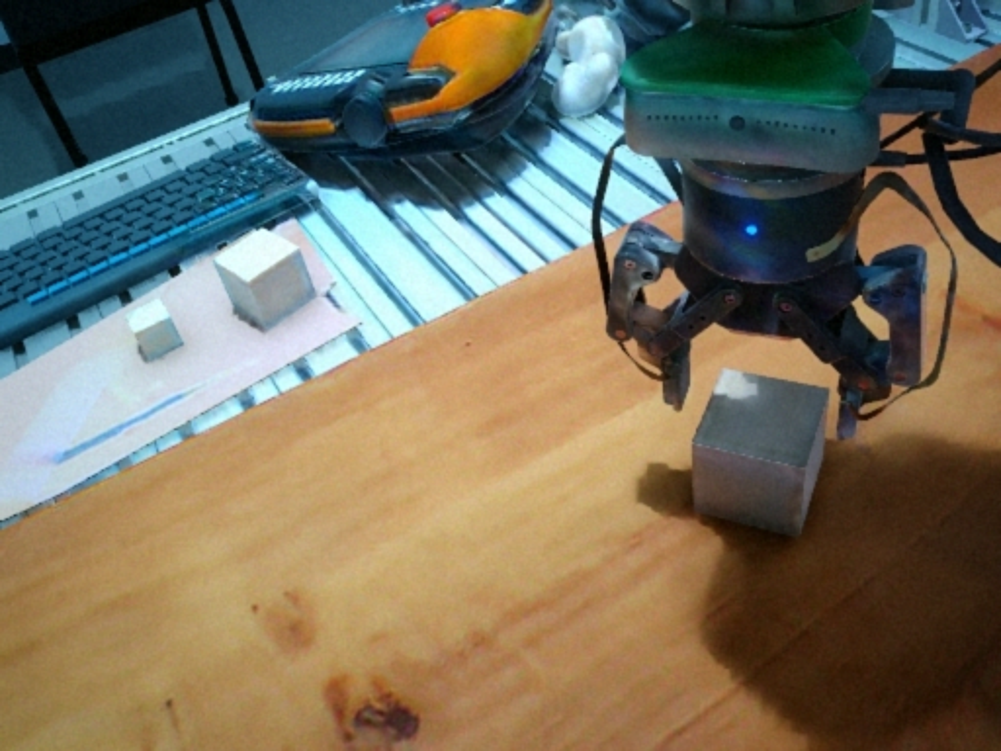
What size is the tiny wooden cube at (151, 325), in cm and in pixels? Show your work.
Real size ~ 3.9 cm
Edge pixels: (142, 307), (166, 353)
Size in pixels = sqrt((166 - 142)**2 + (353 - 307)**2) = 52 px
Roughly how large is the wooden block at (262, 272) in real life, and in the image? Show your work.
Real size ~ 6.6 cm
Edge pixels: (242, 240), (290, 314)
Size in pixels = sqrt((290 - 242)**2 + (314 - 240)**2) = 88 px
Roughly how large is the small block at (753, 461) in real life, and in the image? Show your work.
Real size ~ 8.2 cm
Edge pixels: (739, 521), (775, 377)
Size in pixels = sqrt((775 - 739)**2 + (521 - 377)**2) = 148 px
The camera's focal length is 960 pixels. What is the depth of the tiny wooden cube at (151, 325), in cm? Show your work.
Distance = focal length * real size / size in pixels = 960 * 3.9 / 52 = 72.0 cm
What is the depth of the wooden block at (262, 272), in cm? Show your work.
Distance = focal length * real size / size in pixels = 960 * 6.6 / 88 = 72.0 cm
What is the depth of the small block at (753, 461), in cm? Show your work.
Distance = focal length * real size / size in pixels = 960 * 8.2 / 148 = 53.2 cm
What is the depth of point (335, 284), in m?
0.759
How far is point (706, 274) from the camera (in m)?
0.444
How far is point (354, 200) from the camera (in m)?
0.846
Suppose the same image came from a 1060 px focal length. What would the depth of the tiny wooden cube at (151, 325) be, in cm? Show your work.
Distance = focal length * real size / size in pixels = 1060 * 3.9 / 52 = 79.5 cm
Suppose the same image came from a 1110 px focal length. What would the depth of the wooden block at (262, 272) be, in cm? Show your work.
Distance = focal length * real size / size in pixels = 1110 * 6.6 / 88 = 83.2 cm
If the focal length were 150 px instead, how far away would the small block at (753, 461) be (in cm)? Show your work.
Distance = focal length * real size / size in pixels = 150 * 8.2 / 148 = 8.3 cm
